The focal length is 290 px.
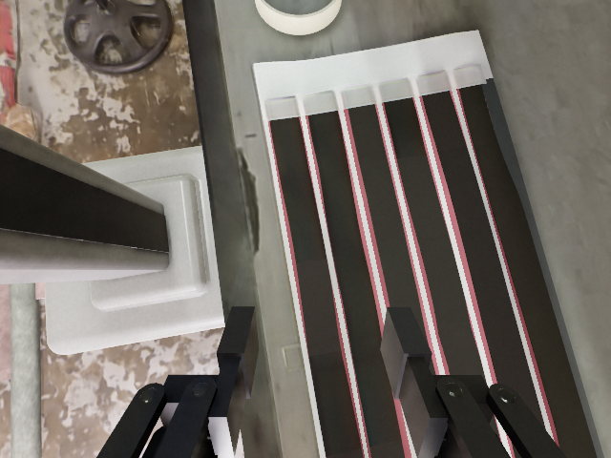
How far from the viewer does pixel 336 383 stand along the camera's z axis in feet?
0.735

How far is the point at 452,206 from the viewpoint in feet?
0.815

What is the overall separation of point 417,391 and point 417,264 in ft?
0.618

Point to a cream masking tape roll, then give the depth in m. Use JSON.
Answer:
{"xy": [317, 25], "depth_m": 0.268}

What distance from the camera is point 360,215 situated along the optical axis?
0.246m

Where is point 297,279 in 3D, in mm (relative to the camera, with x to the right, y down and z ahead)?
(-7, 41, 237)

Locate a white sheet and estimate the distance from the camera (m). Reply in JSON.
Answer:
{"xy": [472, 66], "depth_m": 0.266}

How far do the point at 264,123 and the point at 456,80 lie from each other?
17.9cm

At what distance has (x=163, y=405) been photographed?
61 millimetres

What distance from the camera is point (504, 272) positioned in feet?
0.790

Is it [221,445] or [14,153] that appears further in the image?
[14,153]

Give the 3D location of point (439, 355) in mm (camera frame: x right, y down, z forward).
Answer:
(107, 101, 230)

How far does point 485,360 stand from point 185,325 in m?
0.669

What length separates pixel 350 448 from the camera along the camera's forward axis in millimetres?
217

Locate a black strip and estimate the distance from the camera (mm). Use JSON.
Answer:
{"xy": [335, 423], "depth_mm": 220}

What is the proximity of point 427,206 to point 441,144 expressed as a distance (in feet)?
0.191

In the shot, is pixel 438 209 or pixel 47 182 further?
pixel 47 182

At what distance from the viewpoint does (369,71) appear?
26.6 cm

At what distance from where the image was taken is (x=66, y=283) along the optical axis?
0.720 m
